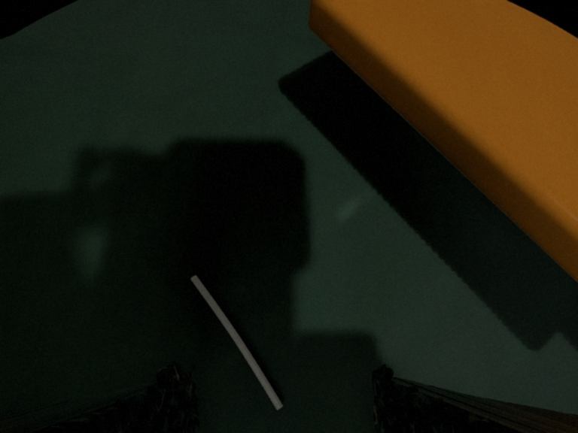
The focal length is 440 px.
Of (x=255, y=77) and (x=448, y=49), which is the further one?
(x=255, y=77)

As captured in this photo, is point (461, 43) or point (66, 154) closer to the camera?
point (461, 43)

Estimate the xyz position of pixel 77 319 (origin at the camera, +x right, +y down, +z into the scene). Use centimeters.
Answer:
(-5.6, 2.7, 11.7)

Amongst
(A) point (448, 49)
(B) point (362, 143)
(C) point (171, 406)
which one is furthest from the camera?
(B) point (362, 143)

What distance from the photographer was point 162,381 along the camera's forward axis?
0.077 metres

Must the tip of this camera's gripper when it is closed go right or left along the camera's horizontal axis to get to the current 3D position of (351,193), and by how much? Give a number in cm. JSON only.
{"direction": "right", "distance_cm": 2.1}

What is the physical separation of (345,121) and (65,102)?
3.73 inches

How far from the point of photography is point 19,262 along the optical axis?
0.402 ft

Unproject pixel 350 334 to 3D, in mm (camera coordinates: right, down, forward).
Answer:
(17, 33, 121)

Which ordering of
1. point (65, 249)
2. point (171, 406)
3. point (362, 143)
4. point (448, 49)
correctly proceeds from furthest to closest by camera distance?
point (362, 143) > point (65, 249) > point (448, 49) > point (171, 406)

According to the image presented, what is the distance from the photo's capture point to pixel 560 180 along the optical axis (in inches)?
3.42

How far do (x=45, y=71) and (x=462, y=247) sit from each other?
15.1 cm

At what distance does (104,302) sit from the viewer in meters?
0.120

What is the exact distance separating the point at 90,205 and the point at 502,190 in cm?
11.1

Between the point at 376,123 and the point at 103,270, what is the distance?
10.0cm

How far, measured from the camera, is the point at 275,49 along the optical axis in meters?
0.164

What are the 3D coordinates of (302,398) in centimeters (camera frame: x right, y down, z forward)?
(0.4, 4.7, 11.3)

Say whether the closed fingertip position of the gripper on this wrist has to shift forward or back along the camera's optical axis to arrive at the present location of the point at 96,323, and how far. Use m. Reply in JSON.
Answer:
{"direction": "forward", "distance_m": 0.021}

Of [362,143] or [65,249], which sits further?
[362,143]

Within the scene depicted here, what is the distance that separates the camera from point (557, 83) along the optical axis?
0.322 ft

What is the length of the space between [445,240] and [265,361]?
0.066 m

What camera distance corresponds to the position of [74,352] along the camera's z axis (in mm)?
114

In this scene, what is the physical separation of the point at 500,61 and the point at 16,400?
0.141 metres

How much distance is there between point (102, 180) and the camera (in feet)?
0.444

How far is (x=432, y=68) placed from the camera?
9.7 centimetres

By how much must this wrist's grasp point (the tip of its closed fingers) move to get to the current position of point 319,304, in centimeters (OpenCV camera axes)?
(1.0, -1.6, 2.8)

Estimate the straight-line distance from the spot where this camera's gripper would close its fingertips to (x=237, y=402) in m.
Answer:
0.020
